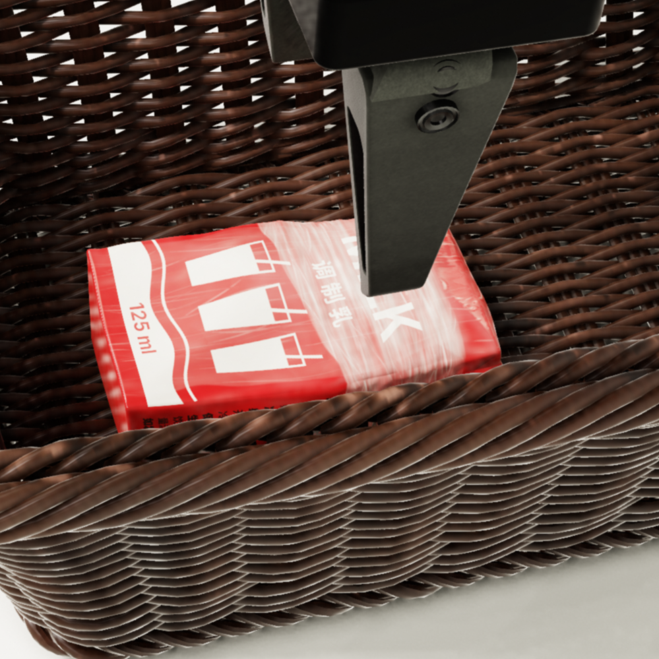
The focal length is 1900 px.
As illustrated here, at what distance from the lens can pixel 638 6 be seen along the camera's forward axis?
499 millimetres

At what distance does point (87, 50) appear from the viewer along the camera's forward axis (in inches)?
18.60

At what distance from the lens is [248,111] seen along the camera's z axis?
1.612 feet

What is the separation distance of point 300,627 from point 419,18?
17.5cm

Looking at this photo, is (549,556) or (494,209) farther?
(494,209)

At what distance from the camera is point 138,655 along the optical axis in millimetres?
414

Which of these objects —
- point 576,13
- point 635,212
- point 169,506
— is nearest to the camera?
point 576,13

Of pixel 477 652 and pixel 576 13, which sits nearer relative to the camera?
pixel 576 13

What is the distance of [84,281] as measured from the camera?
47.9 cm

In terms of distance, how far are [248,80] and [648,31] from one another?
10.9cm

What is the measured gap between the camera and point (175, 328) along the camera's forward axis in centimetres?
41.9

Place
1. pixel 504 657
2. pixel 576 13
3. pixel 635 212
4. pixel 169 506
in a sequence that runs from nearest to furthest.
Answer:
pixel 576 13 < pixel 169 506 < pixel 504 657 < pixel 635 212

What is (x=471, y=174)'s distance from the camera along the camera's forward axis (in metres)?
0.340

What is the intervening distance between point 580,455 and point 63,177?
18.0cm

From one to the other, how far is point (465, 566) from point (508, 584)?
0.062 feet

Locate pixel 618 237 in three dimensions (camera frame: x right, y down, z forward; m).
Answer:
(0.074, -0.024, 0.486)

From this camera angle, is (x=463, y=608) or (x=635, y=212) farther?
(x=635, y=212)

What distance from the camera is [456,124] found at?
0.325m

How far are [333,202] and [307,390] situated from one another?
91 mm

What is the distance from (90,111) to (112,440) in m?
0.169

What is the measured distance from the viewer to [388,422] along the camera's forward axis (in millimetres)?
333

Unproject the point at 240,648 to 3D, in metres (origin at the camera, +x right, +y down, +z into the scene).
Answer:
(-0.020, 0.071, 0.424)

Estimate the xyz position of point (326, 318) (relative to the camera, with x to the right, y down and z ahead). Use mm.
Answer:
(-1, -2, 426)
